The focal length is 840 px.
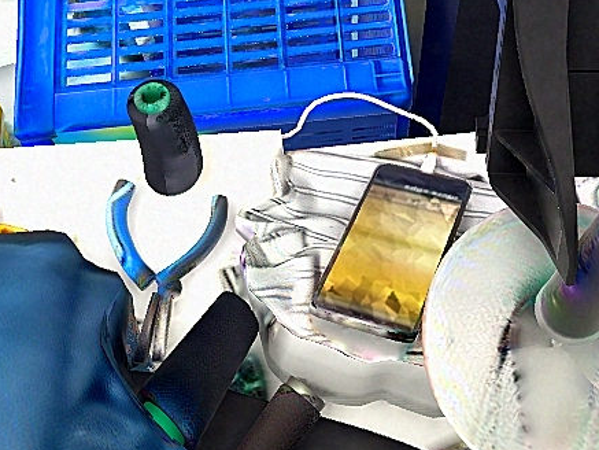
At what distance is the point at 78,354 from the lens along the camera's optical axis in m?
0.533

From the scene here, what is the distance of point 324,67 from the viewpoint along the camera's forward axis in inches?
31.92

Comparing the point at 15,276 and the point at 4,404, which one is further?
the point at 15,276

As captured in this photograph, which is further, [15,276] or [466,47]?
[466,47]

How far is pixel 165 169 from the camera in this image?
636 millimetres

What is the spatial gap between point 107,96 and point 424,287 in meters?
0.409

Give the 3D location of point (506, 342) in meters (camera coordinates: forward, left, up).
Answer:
(0.384, -0.096, -0.054)

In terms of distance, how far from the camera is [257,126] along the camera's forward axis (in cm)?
83.6

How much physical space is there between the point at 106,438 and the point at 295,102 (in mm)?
403

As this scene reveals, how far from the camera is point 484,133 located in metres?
0.374

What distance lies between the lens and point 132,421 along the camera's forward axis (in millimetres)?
517

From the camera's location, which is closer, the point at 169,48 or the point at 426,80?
the point at 169,48

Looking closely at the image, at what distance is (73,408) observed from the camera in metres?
0.500

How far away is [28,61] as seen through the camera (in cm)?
83.6

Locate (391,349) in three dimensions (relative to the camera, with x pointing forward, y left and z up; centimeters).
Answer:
(54.8, -6.1, -8.2)

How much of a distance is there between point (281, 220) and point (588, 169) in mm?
300

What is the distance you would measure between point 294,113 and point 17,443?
0.437 m
